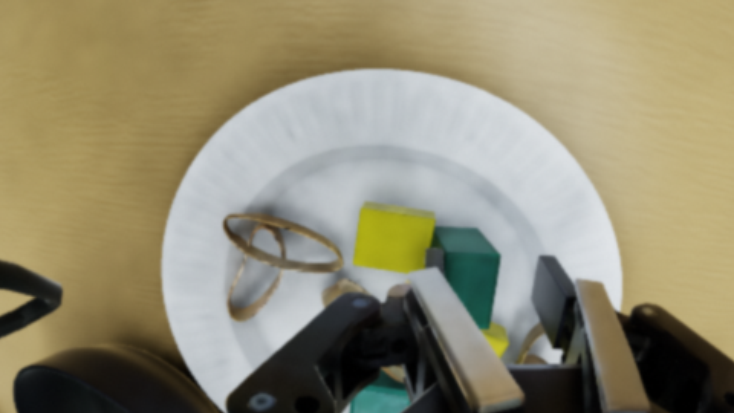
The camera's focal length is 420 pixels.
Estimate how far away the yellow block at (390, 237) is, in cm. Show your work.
Physical size ≈ 3.2 cm
Edges: (356, 232), (430, 244)
Size in pixels = √((430 − 356)² + (244 − 232)²) = 75 px
Depth = focal length × physical size / size in pixels = 420 × 3.2 / 75 = 17.9 cm
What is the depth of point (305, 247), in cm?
19.4
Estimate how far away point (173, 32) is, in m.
0.160
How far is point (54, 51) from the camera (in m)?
0.161
